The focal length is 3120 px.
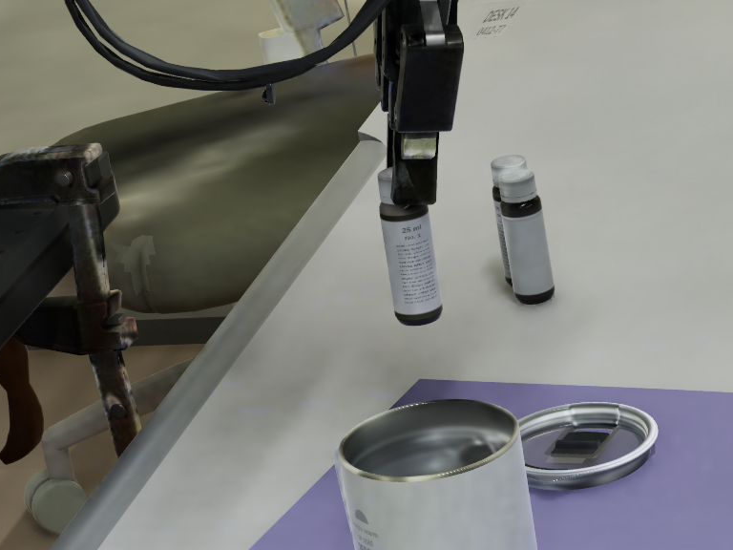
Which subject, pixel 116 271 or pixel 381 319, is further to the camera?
pixel 116 271

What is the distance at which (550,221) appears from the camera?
1956mm

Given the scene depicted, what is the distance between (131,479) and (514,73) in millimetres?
650

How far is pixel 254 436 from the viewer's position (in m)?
1.718

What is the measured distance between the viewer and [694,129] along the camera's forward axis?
81.62 inches

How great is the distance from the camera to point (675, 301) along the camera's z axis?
1805 millimetres

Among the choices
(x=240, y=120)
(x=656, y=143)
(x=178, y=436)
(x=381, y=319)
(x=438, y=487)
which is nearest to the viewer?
(x=438, y=487)

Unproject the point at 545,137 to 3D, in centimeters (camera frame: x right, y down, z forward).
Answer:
(12.1, -9.3, 210.5)

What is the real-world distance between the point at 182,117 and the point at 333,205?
132.3 centimetres

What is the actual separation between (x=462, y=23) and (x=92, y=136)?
1.043m

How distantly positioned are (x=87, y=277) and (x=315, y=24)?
5.595ft

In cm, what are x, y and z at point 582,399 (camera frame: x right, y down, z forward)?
(11.7, 6.7, 169.0)

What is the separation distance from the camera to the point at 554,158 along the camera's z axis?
2.061m

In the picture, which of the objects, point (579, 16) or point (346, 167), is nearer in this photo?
point (346, 167)

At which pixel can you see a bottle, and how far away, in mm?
(406, 228), 1530 mm

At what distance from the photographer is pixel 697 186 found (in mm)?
1973

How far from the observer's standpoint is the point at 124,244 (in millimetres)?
3023

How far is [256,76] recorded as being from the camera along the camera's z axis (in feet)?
4.637
